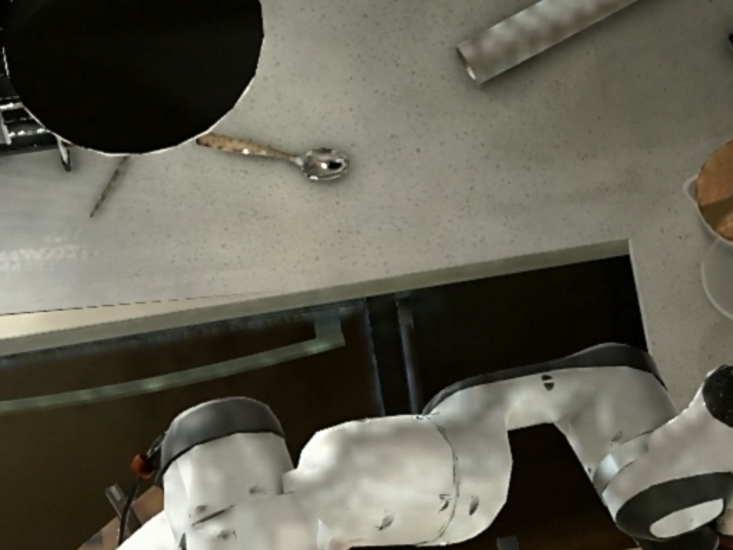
farther item, the spot at 362,396 vs the spot at 146,35: The spot at 362,396
depth to the spot at 309,506: 3.7 metres
nearer item, the spot at 285,302 vs the spot at 155,9: The spot at 155,9
measured distance the spot at 309,506 to the spot at 60,417: 1.0 metres
